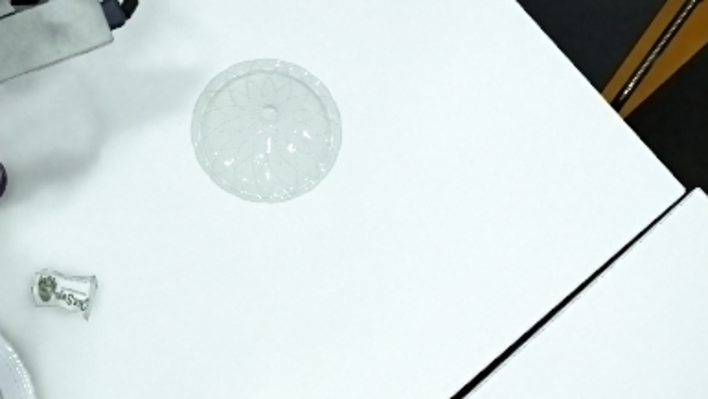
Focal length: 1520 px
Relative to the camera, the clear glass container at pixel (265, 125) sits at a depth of 124 cm.
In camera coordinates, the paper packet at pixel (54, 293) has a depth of 121 cm.
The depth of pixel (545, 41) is 133 cm.
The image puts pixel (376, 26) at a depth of 131 cm.
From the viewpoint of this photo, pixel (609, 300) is 127 cm away.
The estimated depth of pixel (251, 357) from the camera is 123 cm.
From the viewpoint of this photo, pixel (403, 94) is 130 cm away.
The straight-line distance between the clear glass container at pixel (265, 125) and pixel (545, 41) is 27 cm.
